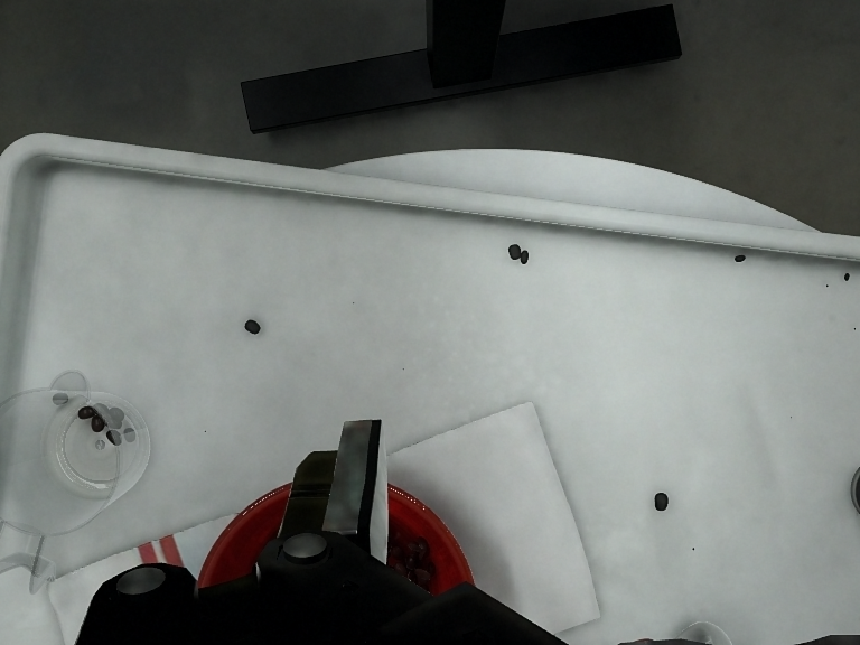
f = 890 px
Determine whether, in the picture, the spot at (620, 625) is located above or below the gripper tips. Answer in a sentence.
The spot at (620, 625) appears below the gripper tips in the picture.
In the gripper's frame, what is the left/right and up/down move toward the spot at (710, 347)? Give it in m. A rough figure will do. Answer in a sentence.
The sideways and vertical offset from the gripper's axis to the spot at (710, 347) is 0.15 m right and 0.12 m down.
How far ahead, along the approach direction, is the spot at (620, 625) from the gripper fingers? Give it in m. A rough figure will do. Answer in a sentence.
Measured along the approach axis, the fingertips are short of the spot at (620, 625) by 0.33 m.
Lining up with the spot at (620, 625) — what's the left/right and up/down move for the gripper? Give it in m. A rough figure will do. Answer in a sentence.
For a straight-on approach to the spot at (620, 625), shift the end effector 0.09 m right and 0.29 m down.
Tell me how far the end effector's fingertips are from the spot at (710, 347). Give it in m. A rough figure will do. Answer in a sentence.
Right now, the spot at (710, 347) is 0.43 m from the gripper tips.
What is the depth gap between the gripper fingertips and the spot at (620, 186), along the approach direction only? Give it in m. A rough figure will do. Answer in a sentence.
The axial distance from the jaws to the spot at (620, 186) is 0.43 m.
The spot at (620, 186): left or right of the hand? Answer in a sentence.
From the hand's current position, the spot at (620, 186) is to the right.
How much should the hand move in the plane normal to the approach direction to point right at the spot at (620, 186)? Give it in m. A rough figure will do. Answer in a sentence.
In the gripper's own frame, pointing the fingers straight at the spot at (620, 186) calls for a shift of 0.09 m right and 0.03 m down.
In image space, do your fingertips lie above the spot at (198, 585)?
Yes.
